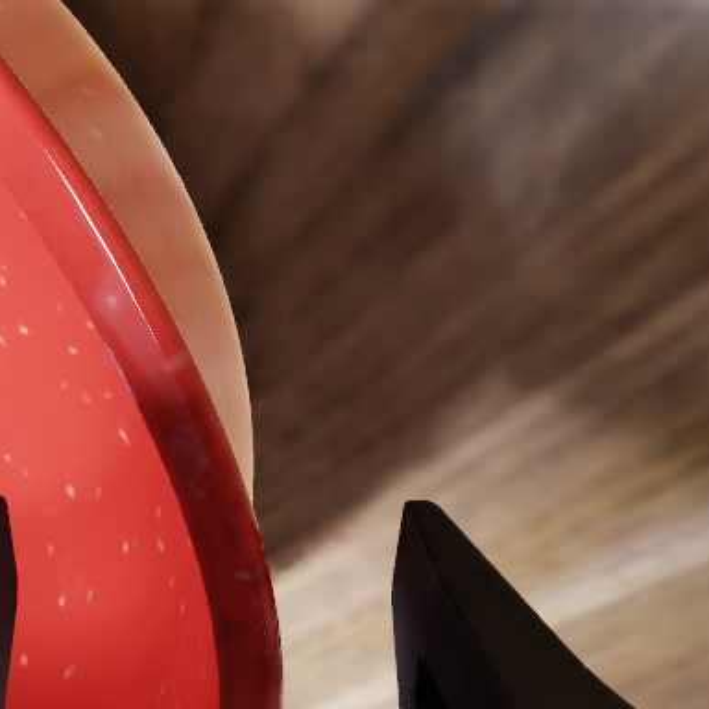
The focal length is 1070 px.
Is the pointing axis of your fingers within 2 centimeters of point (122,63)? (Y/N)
N
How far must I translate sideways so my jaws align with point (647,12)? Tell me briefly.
Relative to the jaws, the side-to-side position of point (647,12) is 4.3 centimeters right.
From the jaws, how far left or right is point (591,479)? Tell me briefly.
Lining my fingers up with point (591,479) takes a sideways move of 4.7 centimeters right.
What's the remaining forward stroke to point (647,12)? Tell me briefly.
The approach depth from the fingertips to point (647,12) is about 2.2 centimeters.
